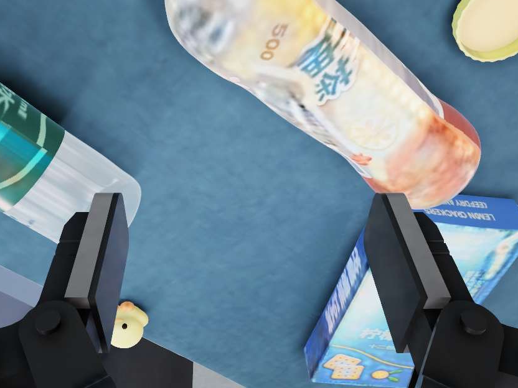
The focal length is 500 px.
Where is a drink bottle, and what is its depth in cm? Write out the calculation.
Position in the image: (411, 147)
Opposite edges: (290, 122), (362, 24)
Size in pixels = sqrt((362 - 290)^2 + (122 - 24)^2) = 122 px
True size ≈ 5.8 cm
Depth = focal length * true size / size in pixels = 500 * 5.8 / 122 = 23.8 cm
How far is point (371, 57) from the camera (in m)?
0.24
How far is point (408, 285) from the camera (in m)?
0.11
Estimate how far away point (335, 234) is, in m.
0.39
